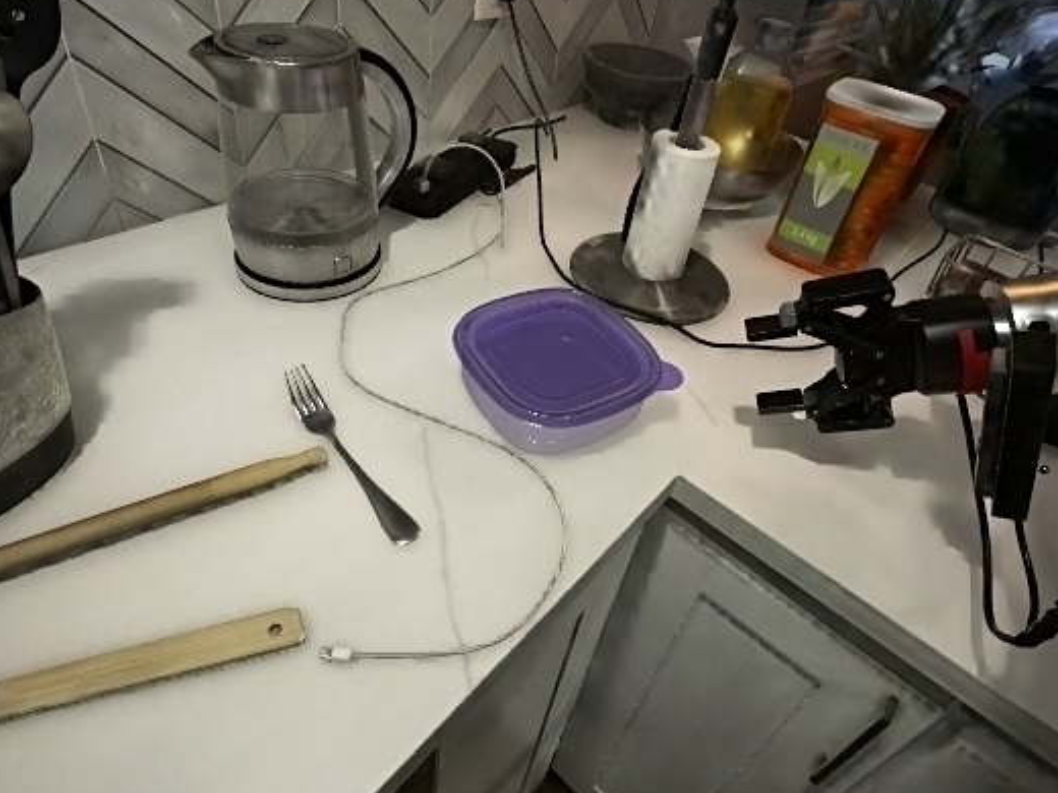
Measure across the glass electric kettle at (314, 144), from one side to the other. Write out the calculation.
Real size ≈ 20.9 cm
Opposite edges: (222, 167), (416, 121)
Size in the image = sqrt((416 - 222)^2 + (167 - 121)^2) = 199 px
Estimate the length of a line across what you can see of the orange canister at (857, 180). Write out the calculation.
Real size ≈ 12.5 cm
Opposite edges: (804, 157), (900, 199)
Size in the image = sqrt((900 - 804)^2 + (199 - 157)^2) = 105 px
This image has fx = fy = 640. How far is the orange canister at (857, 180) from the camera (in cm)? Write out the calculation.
Depth = focal length * real size / size in the image = 640 * 12.5 / 105 = 76.2 cm
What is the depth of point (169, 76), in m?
0.68
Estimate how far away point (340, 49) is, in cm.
57.6
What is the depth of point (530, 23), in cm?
104.5
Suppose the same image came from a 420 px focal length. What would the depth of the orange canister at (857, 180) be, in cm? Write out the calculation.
Depth = focal length * real size / size in the image = 420 * 12.5 / 105 = 50.0 cm
